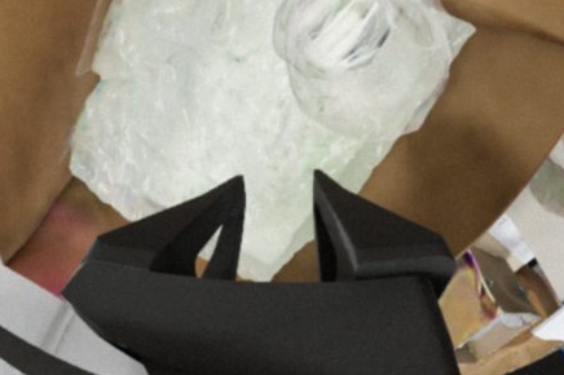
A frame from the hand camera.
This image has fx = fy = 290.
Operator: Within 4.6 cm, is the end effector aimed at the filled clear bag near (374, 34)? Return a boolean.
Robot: False
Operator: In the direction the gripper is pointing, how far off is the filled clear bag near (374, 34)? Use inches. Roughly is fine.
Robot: 7 in
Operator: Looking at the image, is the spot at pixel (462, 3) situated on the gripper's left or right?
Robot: Right
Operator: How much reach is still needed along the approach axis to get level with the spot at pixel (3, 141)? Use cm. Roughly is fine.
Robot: 7 cm
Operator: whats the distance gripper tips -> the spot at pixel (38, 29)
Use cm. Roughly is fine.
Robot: 27 cm
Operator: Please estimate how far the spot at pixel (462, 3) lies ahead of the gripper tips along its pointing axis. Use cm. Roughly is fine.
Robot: 23 cm
